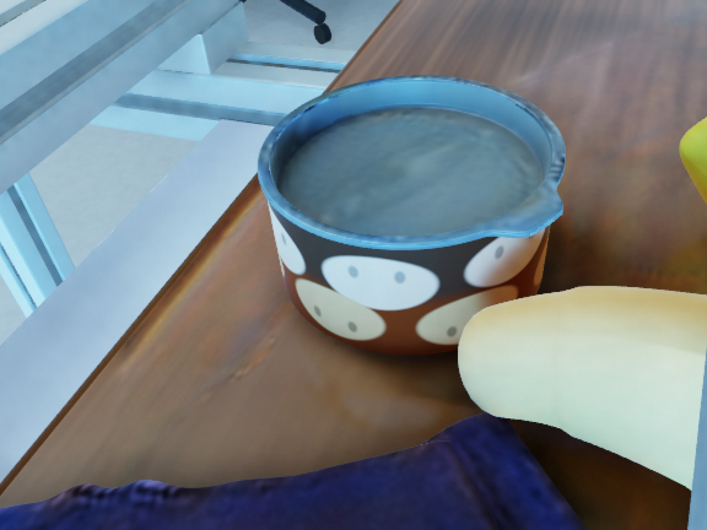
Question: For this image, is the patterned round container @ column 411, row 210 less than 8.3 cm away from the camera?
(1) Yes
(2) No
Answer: 2

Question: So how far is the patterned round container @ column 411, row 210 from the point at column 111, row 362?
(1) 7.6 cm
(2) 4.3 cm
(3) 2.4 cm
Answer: 1

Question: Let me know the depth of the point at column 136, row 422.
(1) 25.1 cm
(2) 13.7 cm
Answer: 2

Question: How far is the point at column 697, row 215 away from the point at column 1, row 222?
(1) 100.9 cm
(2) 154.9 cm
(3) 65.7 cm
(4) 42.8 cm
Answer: 4

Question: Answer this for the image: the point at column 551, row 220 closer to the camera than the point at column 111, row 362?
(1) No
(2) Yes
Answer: 2

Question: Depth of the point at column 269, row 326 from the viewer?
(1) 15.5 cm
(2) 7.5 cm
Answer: 1

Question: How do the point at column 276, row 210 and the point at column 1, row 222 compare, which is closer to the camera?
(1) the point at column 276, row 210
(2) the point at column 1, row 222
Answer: 1

